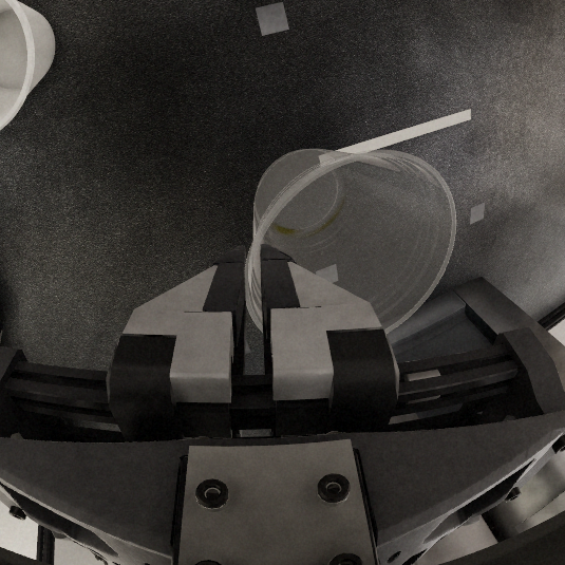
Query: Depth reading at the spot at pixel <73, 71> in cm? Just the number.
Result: 18.9
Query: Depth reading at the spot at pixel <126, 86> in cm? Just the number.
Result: 20.5
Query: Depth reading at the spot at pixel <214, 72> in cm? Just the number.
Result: 21.7
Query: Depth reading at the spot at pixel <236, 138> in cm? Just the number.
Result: 24.9
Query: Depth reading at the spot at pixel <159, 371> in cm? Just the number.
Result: 7.7
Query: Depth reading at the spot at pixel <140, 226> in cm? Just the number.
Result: 26.8
